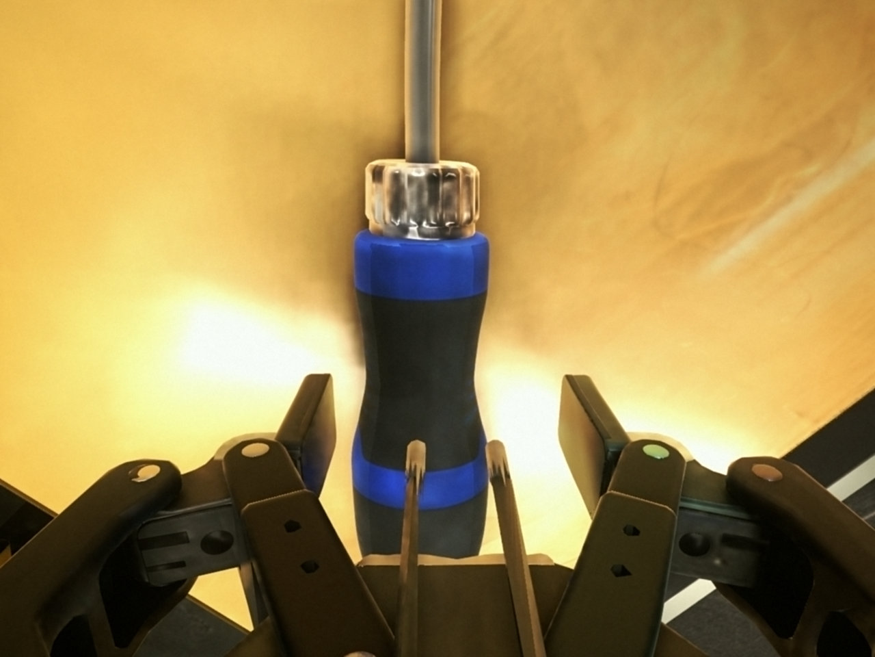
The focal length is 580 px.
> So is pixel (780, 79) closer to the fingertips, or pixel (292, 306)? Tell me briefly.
It's pixel (292, 306).
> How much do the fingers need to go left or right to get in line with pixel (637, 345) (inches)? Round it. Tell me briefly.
It's 2 inches right.
